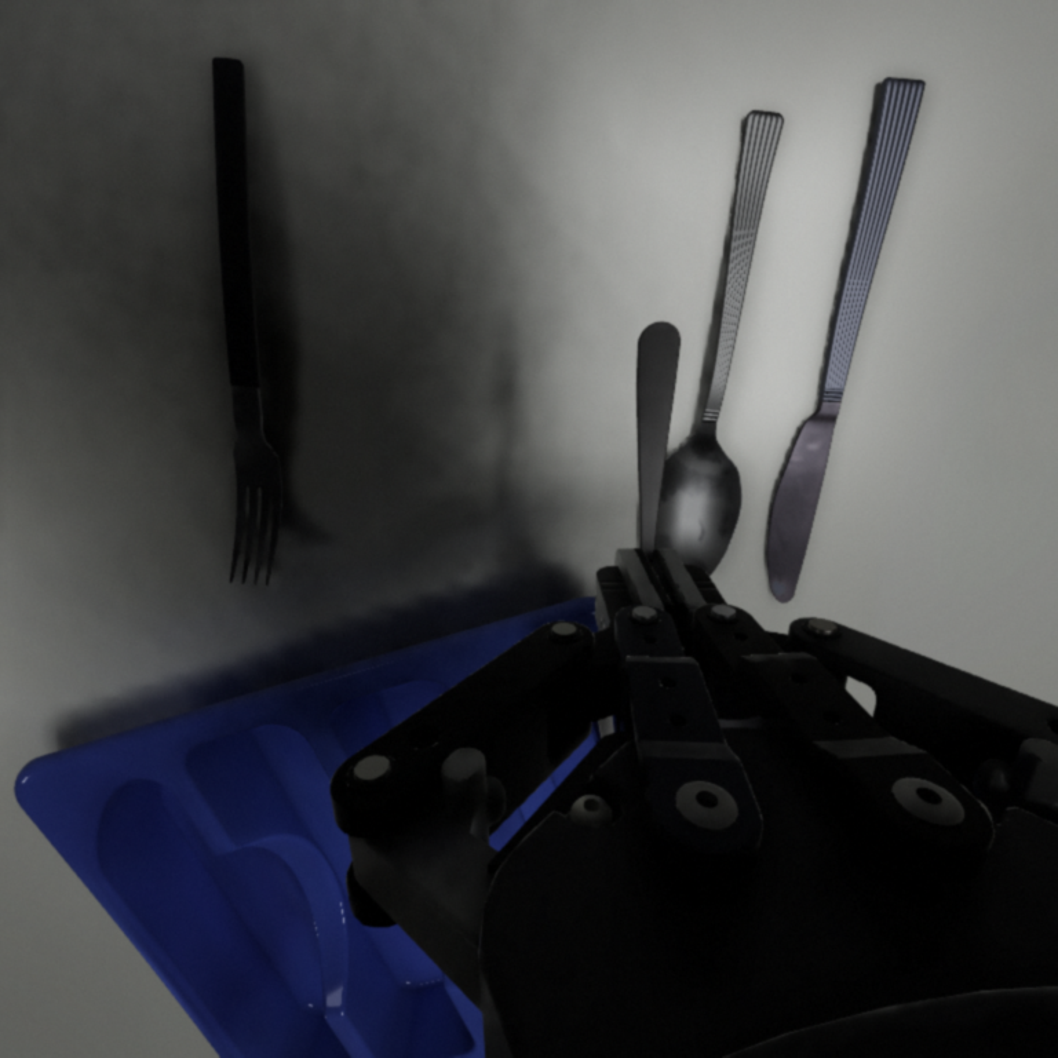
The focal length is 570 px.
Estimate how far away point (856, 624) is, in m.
0.28
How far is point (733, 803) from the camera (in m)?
0.07
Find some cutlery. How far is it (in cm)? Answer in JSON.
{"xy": [894, 92], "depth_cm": 20.3}
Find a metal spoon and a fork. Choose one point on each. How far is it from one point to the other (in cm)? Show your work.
Metal spoon: pixel (652, 368), depth ≈ 14.5 cm
Fork: pixel (230, 119), depth ≈ 20.2 cm
Difference across the image ≈ 17.2 cm
Depth difference = 20.2 − 14.5 = 5.7 cm
Distance = √(difference across the image² + depth difference²) = √(17.2² + 5.7²) = 18.1 cm
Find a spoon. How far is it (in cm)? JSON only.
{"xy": [706, 470], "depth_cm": 25.1}
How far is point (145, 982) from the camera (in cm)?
35.4
